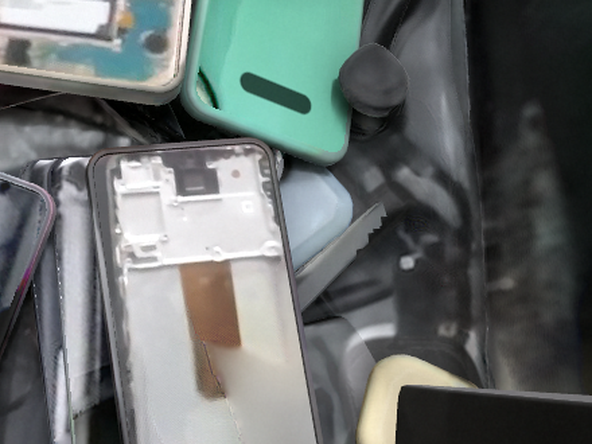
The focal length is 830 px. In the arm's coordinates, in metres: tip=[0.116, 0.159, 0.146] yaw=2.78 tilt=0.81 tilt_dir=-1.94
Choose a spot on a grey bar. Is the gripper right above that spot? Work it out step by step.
Grey bar: at (322, 267)
Where the gripper would land: below the picture
Offset right in the picture ≈ 0.071 m
Offset up in the picture ≈ 0.155 m
Picture right, in the arm's axes = (cos(yaw), sin(yaw)) = (cos(2.78), sin(2.78)) = (-0.935, 0.354)
Picture up, in the arm's axes = (-sin(yaw), cos(yaw)) = (-0.354, -0.935)
Move = offset right × picture right + offset up × picture up = 0.071 × (-0.935, 0.354) + 0.155 × (-0.354, -0.935) = (-0.121, -0.120) m
New position = tip + move = (0.116, 0.159) + (-0.121, -0.120) = (-0.005, 0.039) m
Distance to move = √((-0.121)² + (-0.120)²) = 0.170 m
Lined up (within 0.02 m)? 0.170 ≥ 0.02, so no
